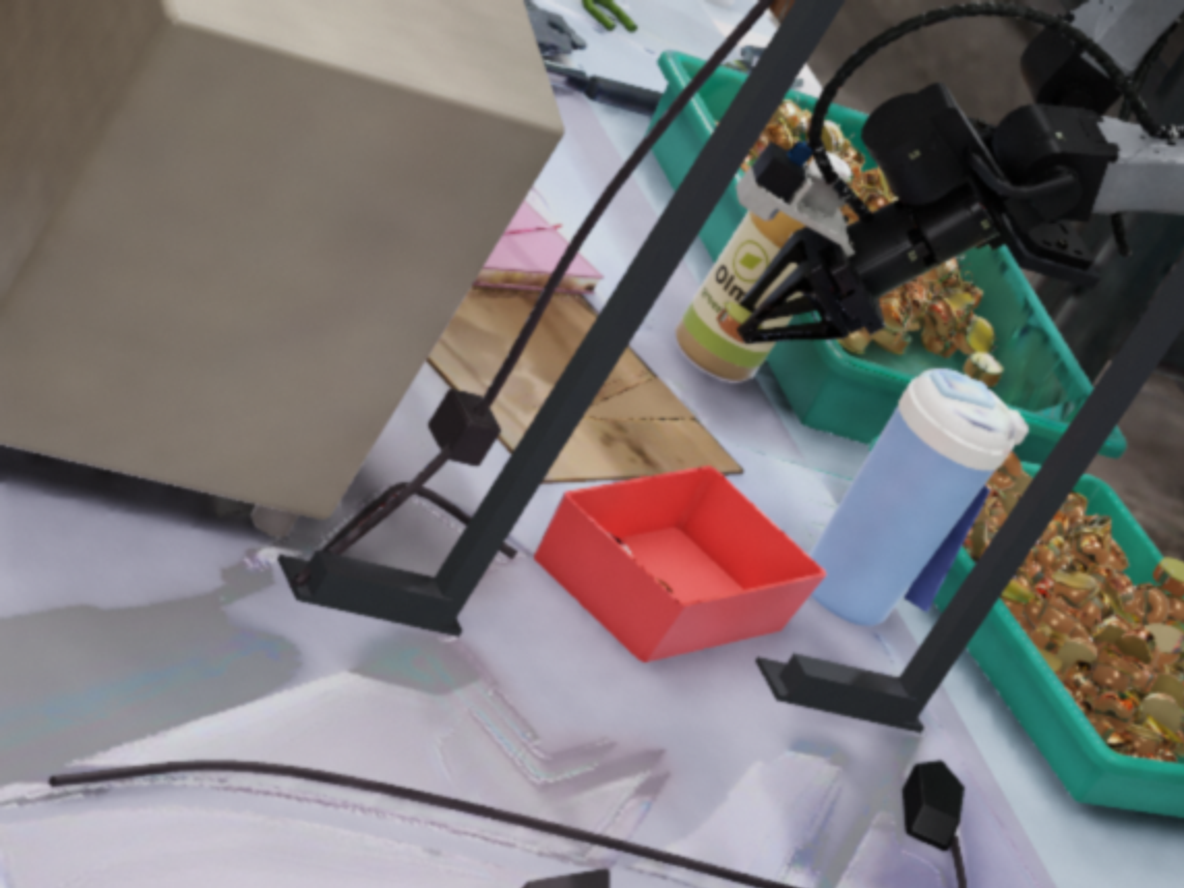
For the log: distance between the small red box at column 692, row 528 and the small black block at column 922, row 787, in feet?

about 1 foot

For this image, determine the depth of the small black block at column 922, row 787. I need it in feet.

about 13 feet

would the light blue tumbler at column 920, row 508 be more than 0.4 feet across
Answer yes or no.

no

